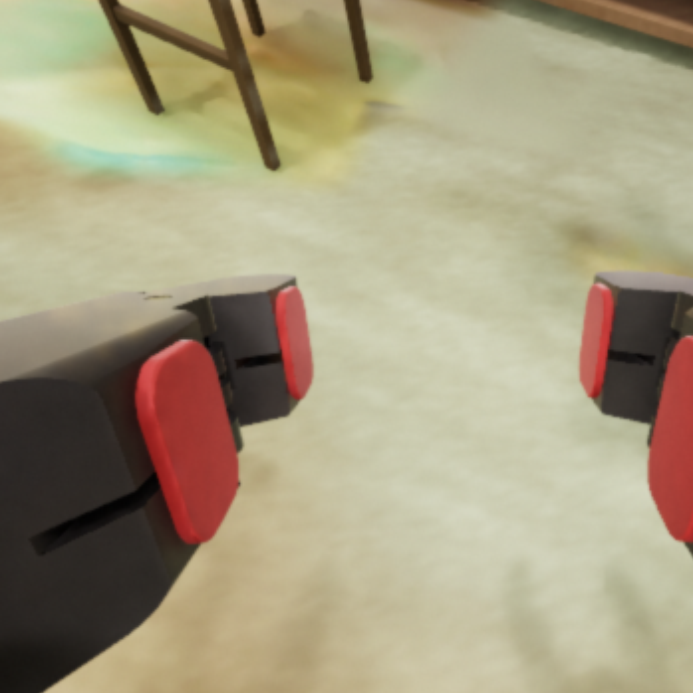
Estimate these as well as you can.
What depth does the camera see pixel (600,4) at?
Around 1.202 meters.
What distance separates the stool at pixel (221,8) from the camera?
Around 0.910 meters.
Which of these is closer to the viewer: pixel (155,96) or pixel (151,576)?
Pixel (151,576).
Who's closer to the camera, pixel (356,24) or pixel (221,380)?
Pixel (221,380).
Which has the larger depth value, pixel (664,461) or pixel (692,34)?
Pixel (692,34).
